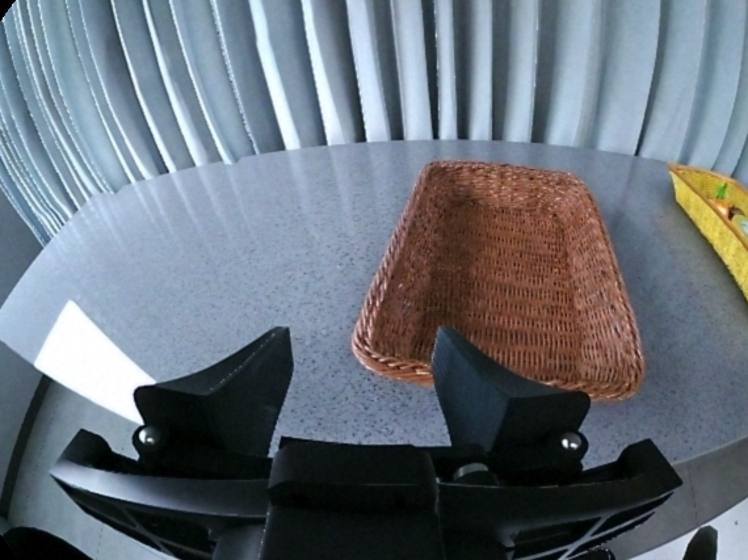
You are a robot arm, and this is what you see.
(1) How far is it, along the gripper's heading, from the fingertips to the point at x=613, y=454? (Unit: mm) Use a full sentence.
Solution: Along where the gripper points, the separation between its tips and the point at x=613, y=454 is 15 millimeters.
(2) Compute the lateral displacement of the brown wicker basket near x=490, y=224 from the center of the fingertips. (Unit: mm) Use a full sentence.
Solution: With respect to the gripper tips, the lateral displacement of the brown wicker basket near x=490, y=224 is 157 millimeters to the right.
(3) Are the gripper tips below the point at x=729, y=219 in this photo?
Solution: Yes.
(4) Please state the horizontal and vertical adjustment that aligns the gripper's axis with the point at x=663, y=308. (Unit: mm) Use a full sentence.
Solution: To line the gripper up with the point at x=663, y=308 in its own frame, it should move 358 millimeters to the right and 74 millimeters down.
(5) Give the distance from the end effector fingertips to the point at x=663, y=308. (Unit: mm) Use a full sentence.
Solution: Right now, the point at x=663, y=308 is 390 millimeters from the gripper tips.
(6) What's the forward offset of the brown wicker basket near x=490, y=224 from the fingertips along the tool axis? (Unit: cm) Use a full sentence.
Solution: The approach-axis offset between the TCP and the brown wicker basket near x=490, y=224 is 29.0 centimeters.
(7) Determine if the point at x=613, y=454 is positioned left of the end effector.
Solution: no
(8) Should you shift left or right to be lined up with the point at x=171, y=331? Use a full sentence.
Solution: With the gripper as reference, the point at x=171, y=331 sits to the left.
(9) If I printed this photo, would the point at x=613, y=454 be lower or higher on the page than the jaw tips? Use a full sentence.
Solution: In the photo, the point at x=613, y=454 appears lower than the jaw tips.
